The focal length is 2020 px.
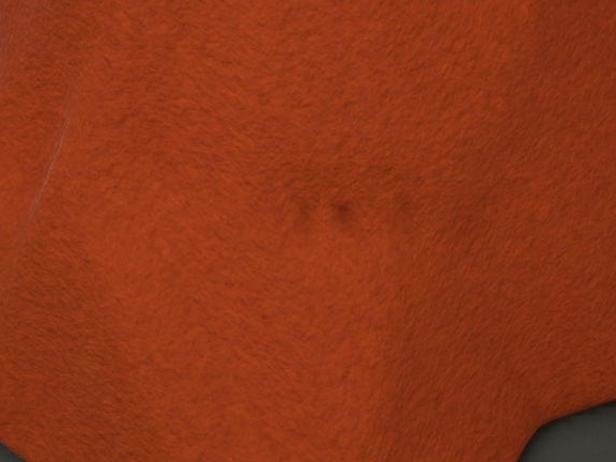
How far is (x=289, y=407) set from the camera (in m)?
0.388

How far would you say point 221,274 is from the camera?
384 mm

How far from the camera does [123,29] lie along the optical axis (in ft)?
1.216

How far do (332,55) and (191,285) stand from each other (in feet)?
0.179

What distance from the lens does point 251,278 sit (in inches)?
15.01

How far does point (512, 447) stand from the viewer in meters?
0.413

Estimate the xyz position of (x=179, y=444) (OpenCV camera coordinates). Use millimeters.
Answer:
(-25, 42, 396)

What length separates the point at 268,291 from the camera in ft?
1.249

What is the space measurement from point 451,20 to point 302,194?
4.2cm

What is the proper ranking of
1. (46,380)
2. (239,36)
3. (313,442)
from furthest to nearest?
(46,380) → (313,442) → (239,36)

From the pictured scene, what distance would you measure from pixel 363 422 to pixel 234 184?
52 millimetres

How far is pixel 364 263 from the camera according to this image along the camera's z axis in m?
0.380

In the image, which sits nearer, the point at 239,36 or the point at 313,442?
the point at 239,36

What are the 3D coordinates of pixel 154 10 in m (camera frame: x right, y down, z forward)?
(-0.028, -0.040, 0.369)

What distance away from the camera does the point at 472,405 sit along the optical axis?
404mm

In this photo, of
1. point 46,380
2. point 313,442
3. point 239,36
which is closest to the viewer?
point 239,36

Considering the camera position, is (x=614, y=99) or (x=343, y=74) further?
(x=614, y=99)

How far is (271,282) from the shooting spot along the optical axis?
0.380 m

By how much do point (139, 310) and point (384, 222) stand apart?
1.98 inches

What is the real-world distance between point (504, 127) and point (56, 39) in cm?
8.7

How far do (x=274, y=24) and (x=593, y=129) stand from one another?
0.241 ft

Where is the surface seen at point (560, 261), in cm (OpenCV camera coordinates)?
(5.0, 0.6, 40.3)

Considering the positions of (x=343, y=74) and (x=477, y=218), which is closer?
(x=343, y=74)
